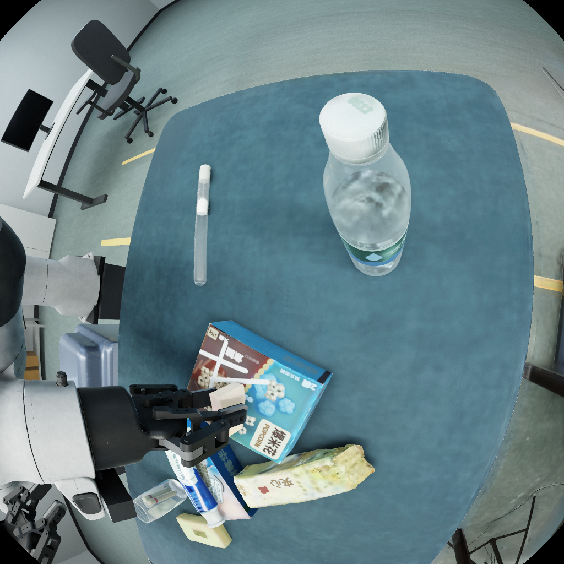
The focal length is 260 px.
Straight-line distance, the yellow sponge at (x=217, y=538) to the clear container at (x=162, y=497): 137 millimetres.
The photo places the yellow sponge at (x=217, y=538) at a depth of 303 millimetres.
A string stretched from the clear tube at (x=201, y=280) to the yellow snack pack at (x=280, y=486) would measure 316 millimetres.
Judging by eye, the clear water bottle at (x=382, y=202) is 136 millimetres from the camera.
